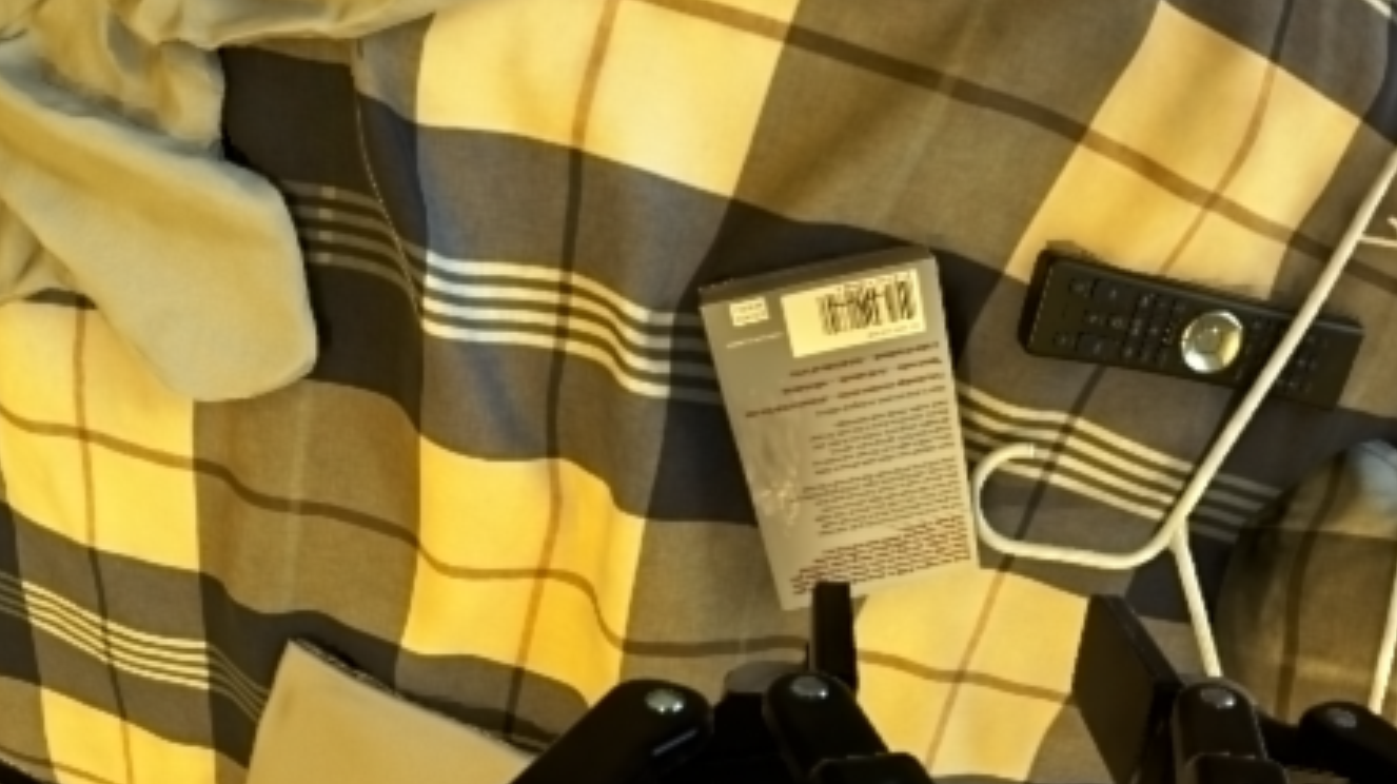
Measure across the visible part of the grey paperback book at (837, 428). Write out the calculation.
Actual span ≈ 10.3 cm
Opposite edges: (740, 448), (957, 405)
Span in the image = √((957 - 740)² + (448 - 405)²) = 221 px
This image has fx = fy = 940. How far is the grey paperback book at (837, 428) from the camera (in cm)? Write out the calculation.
Depth = focal length · actual span / span in the image = 940 · 10.3 / 221 = 43.8 cm
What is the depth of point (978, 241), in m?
0.429
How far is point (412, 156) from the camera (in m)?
0.371
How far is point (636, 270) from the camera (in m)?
0.408
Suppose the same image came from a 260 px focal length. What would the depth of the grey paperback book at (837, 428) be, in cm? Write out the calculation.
Depth = focal length · actual span / span in the image = 260 · 10.3 / 221 = 12.1 cm
